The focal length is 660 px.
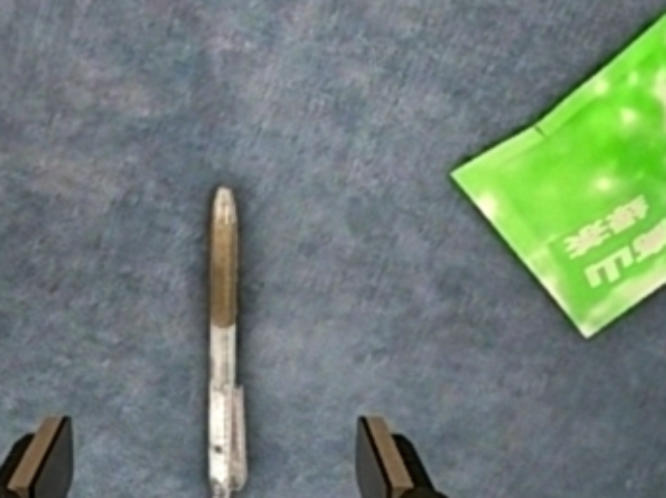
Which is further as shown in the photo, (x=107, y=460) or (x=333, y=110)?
(x=107, y=460)

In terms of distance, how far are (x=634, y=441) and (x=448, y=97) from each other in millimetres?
170

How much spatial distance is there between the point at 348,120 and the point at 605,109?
96 millimetres

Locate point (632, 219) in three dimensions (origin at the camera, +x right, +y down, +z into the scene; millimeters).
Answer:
(112, -13, 275)

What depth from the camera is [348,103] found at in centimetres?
25.2

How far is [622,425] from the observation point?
306 millimetres

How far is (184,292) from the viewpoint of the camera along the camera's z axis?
10.25 inches

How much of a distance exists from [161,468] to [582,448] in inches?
7.09

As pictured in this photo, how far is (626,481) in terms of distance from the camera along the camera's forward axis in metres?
0.31

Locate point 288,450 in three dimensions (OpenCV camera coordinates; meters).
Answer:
(-0.021, 0.085, 0.285)

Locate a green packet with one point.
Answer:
(572, 213)

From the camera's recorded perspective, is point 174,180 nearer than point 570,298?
Yes

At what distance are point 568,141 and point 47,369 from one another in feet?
0.74

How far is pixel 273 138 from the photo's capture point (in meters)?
0.25

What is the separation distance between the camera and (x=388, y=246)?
26.9 centimetres

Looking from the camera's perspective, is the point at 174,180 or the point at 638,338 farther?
the point at 638,338

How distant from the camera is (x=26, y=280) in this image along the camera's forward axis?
249mm

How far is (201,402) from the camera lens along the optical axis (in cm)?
27.4
